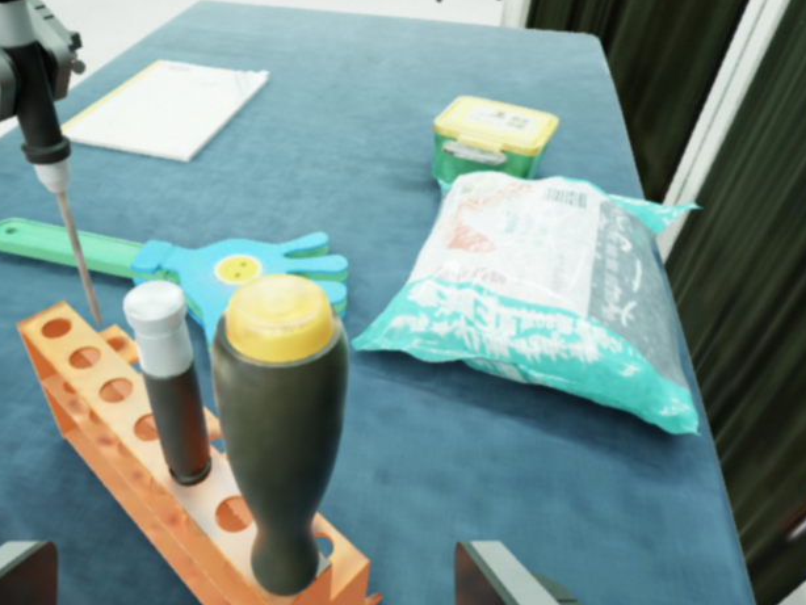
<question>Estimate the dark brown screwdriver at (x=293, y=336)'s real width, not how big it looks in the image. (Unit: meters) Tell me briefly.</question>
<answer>Around 0.028 m across.</answer>
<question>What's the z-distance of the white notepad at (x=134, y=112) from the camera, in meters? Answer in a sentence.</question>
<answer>It's 0.629 m away.</answer>
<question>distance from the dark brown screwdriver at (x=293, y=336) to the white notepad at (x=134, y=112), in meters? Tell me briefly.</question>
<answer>Approximately 0.573 m.</answer>
